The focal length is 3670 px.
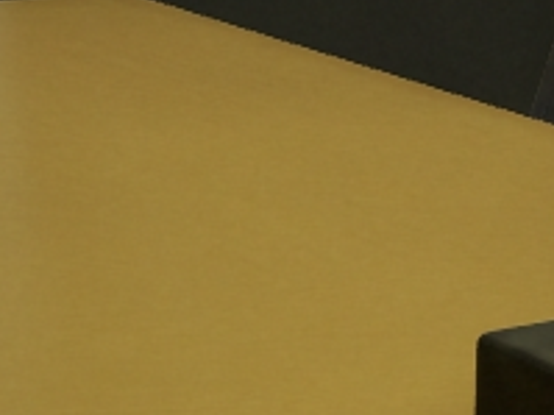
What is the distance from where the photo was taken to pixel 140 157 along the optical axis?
806 millimetres

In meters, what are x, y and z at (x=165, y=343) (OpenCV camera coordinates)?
(-0.020, 0.024, 0.648)

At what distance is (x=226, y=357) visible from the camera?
0.639 m

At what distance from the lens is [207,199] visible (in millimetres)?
764

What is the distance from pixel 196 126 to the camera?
840mm

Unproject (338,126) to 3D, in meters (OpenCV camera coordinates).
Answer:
(0.014, -0.018, 0.840)

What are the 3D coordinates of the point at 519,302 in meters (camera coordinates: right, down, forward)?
(0.045, 0.018, 0.679)

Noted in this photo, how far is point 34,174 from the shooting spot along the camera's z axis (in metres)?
0.788

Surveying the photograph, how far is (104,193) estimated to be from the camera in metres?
0.769

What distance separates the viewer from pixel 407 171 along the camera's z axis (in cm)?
79.2

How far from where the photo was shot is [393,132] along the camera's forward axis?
2.737 ft

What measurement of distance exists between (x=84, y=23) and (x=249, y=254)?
270 mm

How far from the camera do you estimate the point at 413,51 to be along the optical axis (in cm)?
175.1
